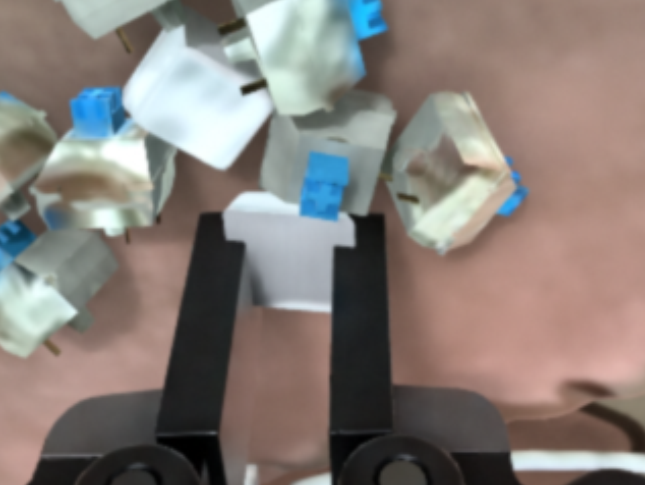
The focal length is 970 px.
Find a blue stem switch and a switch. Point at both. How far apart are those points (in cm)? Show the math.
Blue stem switch: at (446, 137), depth: about 11.5 cm
Switch: at (273, 7), depth: about 9.9 cm
Offset across the image: about 2.2 cm
Depth offset = 11.5 - 9.9 = 1.6 cm
Total distance = sqrt(offset across the image^2 + depth offset^2) = sqrt(2.2^2 + 1.6^2) = 2.7 cm
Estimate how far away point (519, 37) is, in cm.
11.8
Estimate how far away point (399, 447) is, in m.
0.093
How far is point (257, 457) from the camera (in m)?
0.171
